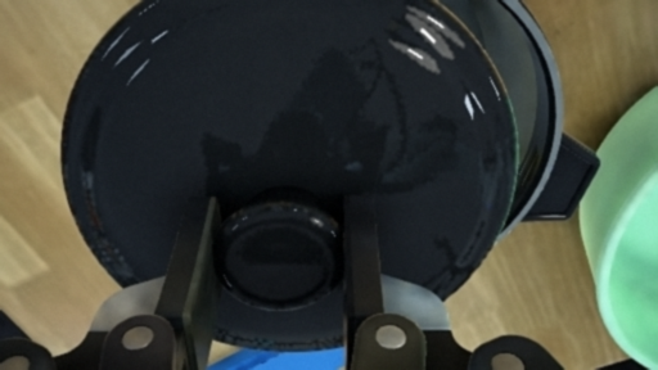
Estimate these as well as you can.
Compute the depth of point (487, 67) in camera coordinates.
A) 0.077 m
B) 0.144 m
B

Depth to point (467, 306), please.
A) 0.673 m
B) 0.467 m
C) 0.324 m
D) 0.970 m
C

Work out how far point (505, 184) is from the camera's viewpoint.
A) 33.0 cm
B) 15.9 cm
B

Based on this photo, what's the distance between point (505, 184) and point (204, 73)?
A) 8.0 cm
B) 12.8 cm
A

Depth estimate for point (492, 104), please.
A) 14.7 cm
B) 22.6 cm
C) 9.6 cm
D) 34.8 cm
A

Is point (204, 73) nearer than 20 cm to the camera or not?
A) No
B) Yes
B

